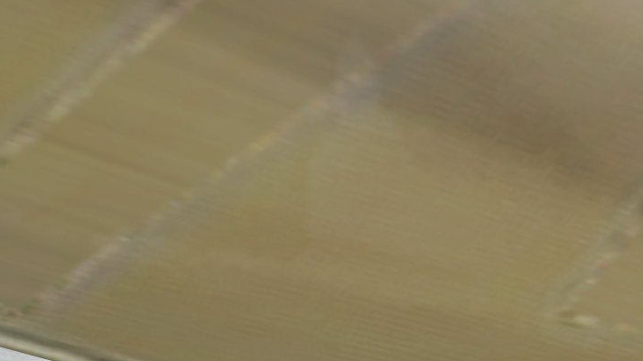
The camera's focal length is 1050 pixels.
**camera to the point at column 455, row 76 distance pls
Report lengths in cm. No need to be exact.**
16 cm

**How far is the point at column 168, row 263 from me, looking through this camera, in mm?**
197 mm

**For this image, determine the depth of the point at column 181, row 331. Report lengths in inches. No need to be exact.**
8 in

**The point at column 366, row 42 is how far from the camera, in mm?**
161 mm

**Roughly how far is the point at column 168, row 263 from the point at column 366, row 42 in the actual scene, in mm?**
63 mm

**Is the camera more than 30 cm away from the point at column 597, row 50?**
no

